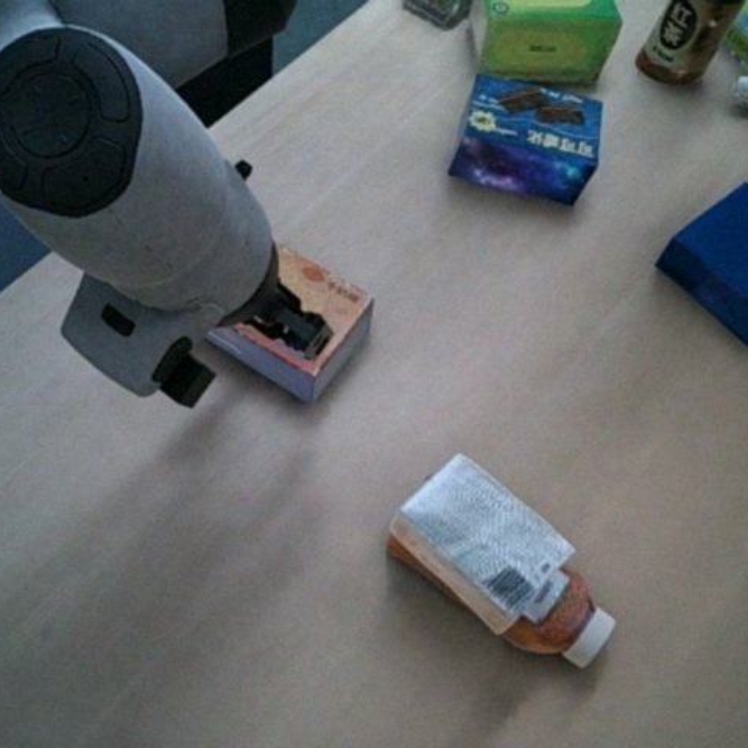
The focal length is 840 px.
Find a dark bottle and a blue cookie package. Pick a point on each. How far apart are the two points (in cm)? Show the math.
Dark bottle: at (689, 36), depth: about 84.7 cm
Blue cookie package: at (521, 158), depth: about 78.9 cm
Offset across the image: about 23.1 cm
Depth offset = 84.7 - 78.9 = 5.8 cm
Distance = sqrt(offset across the image^2 + depth offset^2) = sqrt(23.1^2 + 5.8^2) = 23.8 cm
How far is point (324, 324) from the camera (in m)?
0.53
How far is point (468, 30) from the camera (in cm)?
94.7
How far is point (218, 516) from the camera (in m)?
0.66
